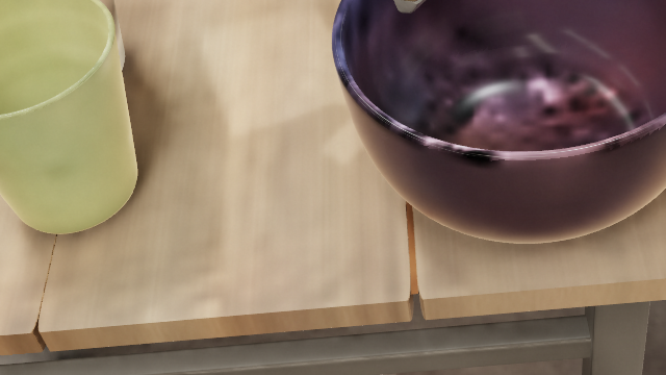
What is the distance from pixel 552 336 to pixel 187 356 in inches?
7.03

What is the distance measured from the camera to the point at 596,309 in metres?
0.50

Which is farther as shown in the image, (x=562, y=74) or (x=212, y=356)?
(x=212, y=356)

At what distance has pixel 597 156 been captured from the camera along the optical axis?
0.35 meters

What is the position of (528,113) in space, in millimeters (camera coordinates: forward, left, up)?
(462, -81, 31)

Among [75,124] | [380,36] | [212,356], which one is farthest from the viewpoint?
[212,356]

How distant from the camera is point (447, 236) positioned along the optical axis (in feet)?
1.41

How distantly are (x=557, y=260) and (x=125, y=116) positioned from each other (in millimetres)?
179

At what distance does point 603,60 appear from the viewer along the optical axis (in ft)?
1.52

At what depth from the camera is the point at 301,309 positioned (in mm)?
417

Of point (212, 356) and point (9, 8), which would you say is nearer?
point (9, 8)

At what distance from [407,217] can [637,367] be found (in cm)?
16.6

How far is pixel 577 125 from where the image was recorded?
45.3 cm

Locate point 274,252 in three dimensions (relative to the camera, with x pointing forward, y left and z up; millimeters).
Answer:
(438, 23, -26)

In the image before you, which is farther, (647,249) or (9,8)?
(9,8)

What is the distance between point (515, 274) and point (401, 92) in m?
0.09

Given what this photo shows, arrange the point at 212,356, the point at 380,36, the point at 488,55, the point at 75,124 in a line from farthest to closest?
the point at 212,356, the point at 488,55, the point at 380,36, the point at 75,124

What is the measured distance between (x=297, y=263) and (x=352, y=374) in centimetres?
13.0

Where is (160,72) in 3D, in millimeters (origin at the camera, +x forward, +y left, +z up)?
(524, 82, 55)

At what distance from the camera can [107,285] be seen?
17.25 inches

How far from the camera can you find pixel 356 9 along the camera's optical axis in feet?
1.40

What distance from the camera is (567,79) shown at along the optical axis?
46.8 cm

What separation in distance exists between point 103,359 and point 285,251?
0.541 feet
